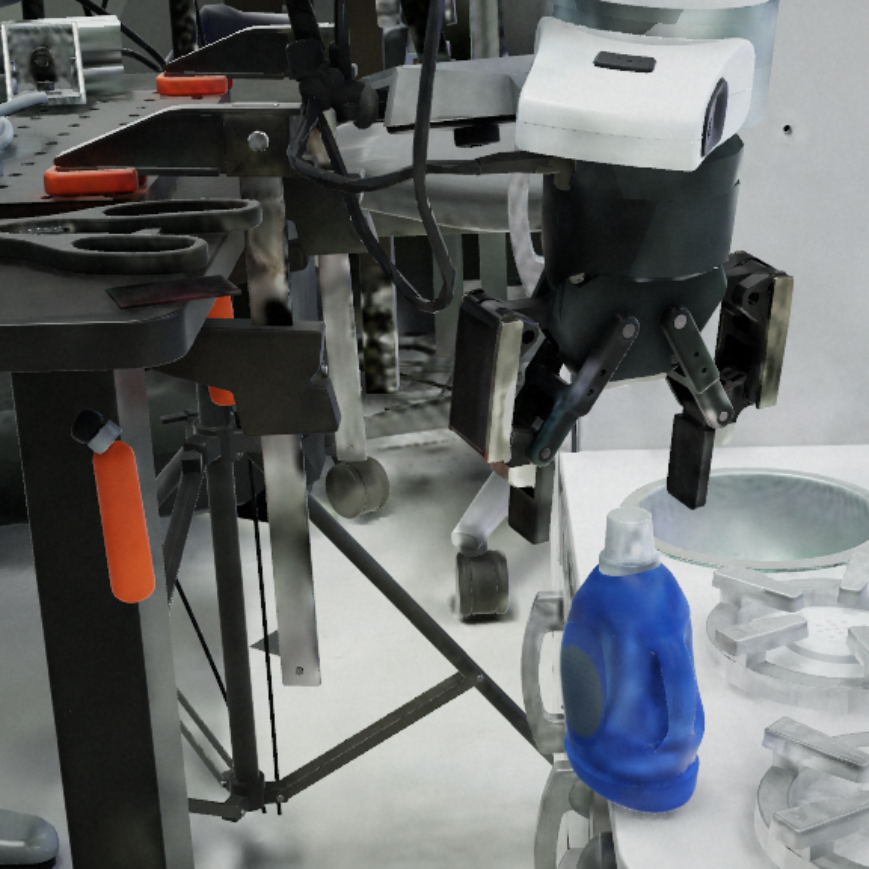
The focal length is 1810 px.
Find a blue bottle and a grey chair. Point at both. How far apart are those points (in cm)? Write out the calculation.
Blue bottle: pixel (646, 690), depth ≈ 75.5 cm
Grey chair: pixel (482, 563), depth ≈ 201.5 cm
Difference across the image ≈ 5.4 cm
Depth difference = 201.5 - 75.5 = 126.0 cm
Distance = √(difference across the image² + depth difference²) = √(5.4² + 126.0²) = 126.1 cm
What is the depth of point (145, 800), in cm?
93.5
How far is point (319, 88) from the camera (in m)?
0.71
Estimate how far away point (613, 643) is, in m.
0.75
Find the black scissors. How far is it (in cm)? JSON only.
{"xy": [109, 230], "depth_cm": 69.4}
